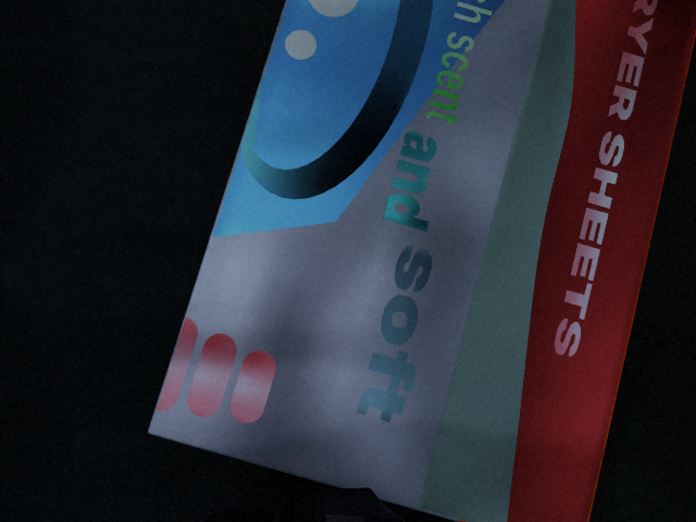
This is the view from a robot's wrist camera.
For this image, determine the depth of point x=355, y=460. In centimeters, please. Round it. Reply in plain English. Approximately 12cm.
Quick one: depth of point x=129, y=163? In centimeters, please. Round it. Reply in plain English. Roughly 21cm.
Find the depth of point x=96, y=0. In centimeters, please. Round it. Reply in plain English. It's about 21cm away.
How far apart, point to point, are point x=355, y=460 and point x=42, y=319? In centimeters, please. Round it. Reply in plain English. It's about 12cm.
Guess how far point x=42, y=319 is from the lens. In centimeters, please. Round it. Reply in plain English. I'd estimate 20cm.
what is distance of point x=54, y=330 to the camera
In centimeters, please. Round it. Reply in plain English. Estimated at 20cm.
